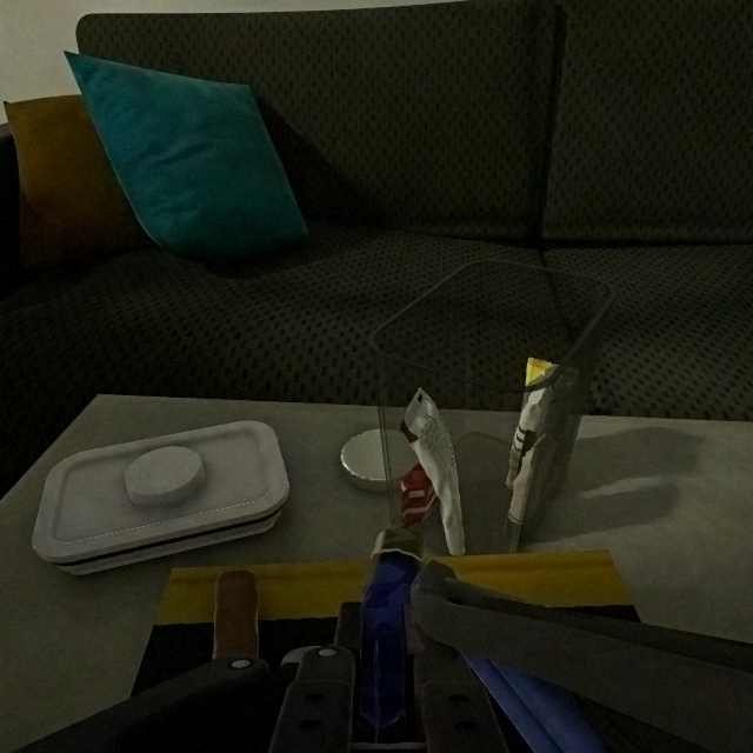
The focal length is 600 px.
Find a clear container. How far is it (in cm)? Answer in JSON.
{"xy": [441, 480], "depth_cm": 34.8}
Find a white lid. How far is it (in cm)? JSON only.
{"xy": [221, 493], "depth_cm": 40.7}
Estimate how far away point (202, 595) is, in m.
0.314
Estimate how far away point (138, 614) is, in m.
0.361
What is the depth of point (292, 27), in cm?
96.8
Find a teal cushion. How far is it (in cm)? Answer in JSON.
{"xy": [179, 142], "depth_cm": 79.8}
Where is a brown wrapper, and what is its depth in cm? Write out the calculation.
Pixel: (242, 586)
Edges: (214, 615), (257, 615)
Apparent span = 257 - 214 = 43 px
Physical span ≈ 2.0 cm
Depth = focal length · physical span / apparent span = 600 · 2.0 / 43 = 27.9 cm
